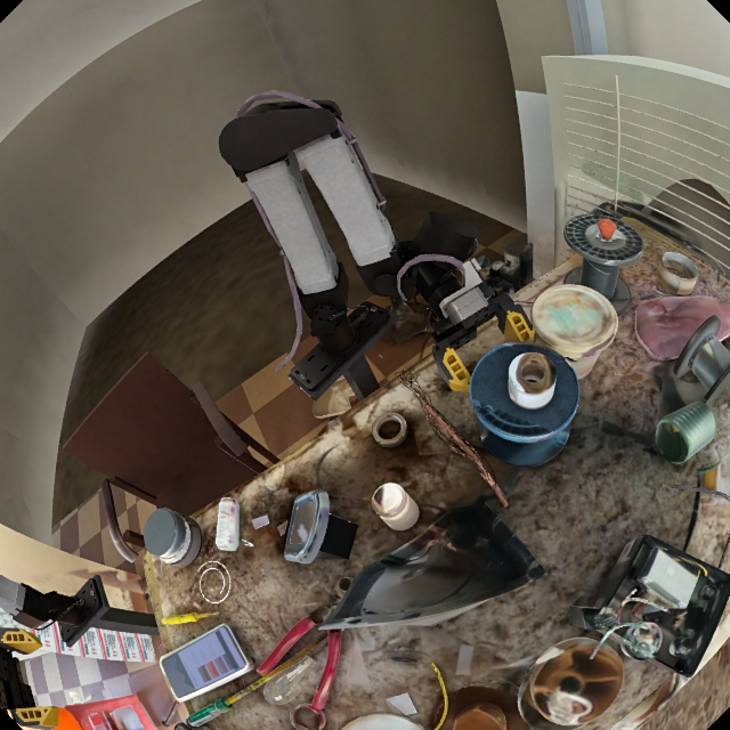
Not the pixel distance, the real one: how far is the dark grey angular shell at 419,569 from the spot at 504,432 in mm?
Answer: 169 mm
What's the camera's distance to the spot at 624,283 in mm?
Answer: 483 mm
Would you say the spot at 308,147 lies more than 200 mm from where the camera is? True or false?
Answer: True
